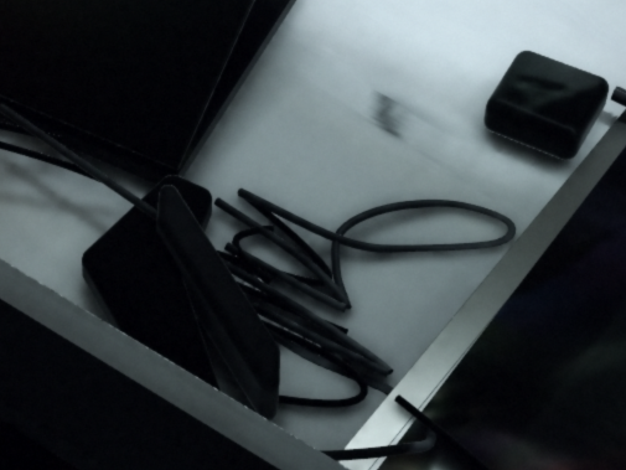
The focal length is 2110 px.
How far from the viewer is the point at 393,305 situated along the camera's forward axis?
128.9 cm

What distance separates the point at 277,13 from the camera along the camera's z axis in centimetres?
142.5

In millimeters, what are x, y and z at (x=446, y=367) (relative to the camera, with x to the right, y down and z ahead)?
(79, 79, 1255)

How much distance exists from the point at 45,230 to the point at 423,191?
0.790ft

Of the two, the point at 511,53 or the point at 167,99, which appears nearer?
the point at 167,99

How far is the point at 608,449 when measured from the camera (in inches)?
48.18

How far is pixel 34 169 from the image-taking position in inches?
52.86

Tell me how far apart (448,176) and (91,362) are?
1.059 ft

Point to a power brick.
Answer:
(190, 277)

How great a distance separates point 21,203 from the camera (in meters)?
1.324

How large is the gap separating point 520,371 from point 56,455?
0.281m

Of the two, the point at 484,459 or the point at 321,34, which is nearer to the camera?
the point at 484,459

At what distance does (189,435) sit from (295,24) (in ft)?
1.339

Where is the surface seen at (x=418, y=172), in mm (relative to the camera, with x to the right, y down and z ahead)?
(68, -40, 1359)

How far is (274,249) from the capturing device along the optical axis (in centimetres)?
131.2

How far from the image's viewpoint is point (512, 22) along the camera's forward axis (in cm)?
145.2

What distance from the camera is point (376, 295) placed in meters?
1.293

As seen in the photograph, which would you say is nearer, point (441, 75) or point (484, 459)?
point (484, 459)
